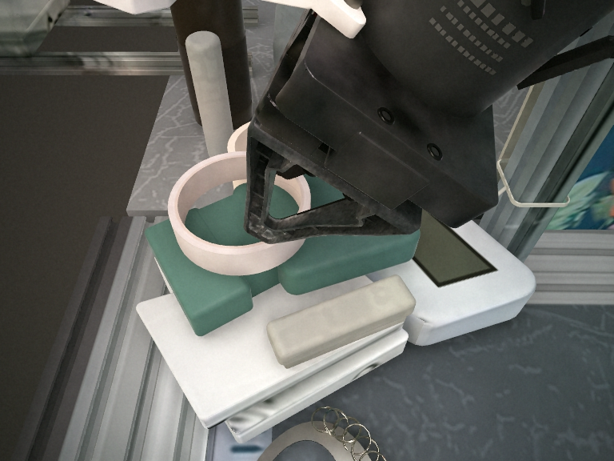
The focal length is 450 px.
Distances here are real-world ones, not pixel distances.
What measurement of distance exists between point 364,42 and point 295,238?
8.8cm

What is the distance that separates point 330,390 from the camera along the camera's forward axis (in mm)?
297

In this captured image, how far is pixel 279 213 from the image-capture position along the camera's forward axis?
30.8 centimetres

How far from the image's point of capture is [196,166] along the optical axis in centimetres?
30.7

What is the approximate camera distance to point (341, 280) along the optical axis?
0.301 metres

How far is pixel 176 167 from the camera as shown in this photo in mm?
447

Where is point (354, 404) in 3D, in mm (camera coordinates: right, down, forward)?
(31, 115, 299)

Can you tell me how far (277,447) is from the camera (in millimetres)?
279

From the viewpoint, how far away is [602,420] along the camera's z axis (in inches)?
11.61

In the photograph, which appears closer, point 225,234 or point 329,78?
point 329,78

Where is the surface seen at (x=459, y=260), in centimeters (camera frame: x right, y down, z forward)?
(10.9, 2.1, 32.3)

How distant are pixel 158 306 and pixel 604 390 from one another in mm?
304

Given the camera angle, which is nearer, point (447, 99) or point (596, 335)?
point (447, 99)

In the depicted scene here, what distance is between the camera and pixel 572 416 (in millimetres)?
296

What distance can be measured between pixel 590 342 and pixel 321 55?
0.326m

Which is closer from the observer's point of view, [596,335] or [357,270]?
[357,270]

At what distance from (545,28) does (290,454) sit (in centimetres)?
26.3
